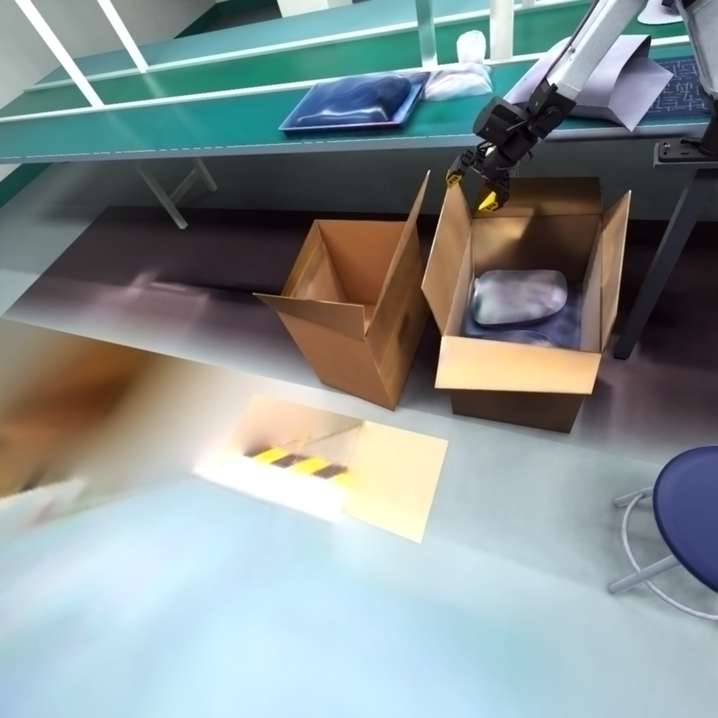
Q: The spot at [495, 231] is how far from the camera? (in feet)
A: 4.5 ft
Q: Give the depth of the large brown carton seen at [378, 326] relative to the camera. (in feet)
A: 4.2 ft
Q: Please report how much more distance separates the camera from the brown packing carton seen at [575, 225] than from the stool seen at [691, 528]. (in feet)
A: 1.7 ft
